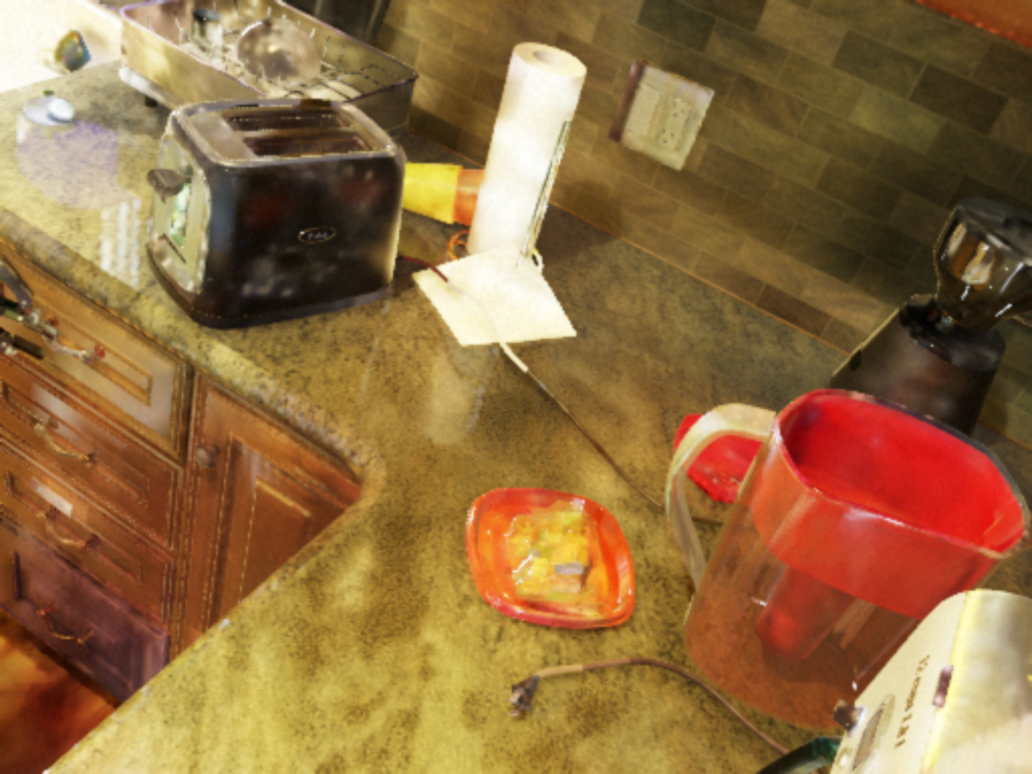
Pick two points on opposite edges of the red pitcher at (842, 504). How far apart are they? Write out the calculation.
Actual size ≈ 28.2 cm
Edge pixels: (686, 653), (933, 419)
Size in the image = √((933 − 686)² + (653 − 419)²) = 340 px
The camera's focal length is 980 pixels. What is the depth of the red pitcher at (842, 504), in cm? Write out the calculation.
Distance = focal length × actual size / size in the image = 980 × 28.2 / 340 = 81.3 cm
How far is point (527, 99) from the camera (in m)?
1.102
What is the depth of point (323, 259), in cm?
104.2
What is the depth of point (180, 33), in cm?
134.6
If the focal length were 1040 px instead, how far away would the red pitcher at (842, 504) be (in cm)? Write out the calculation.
Distance = focal length × actual size / size in the image = 1040 × 28.2 / 340 = 86.3 cm
